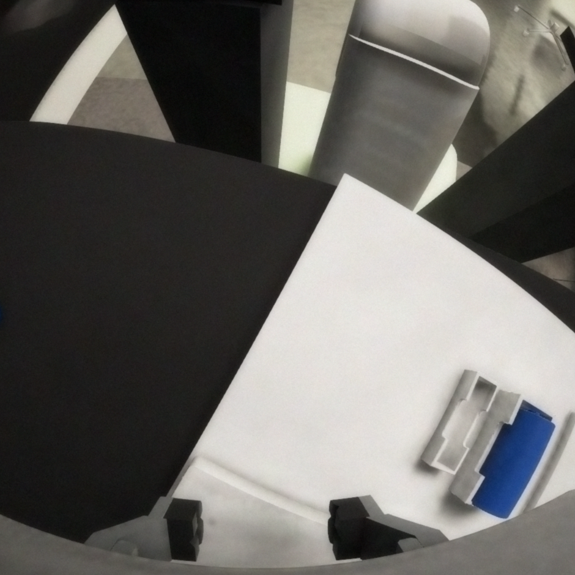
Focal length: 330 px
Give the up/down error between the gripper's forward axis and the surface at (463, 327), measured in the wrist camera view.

Up 0.067m.

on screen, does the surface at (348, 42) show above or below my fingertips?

Above.

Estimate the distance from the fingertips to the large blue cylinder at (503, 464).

Approx. 0.128m.

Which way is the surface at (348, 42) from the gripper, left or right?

Right.

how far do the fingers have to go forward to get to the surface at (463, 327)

Approx. 0.049m.

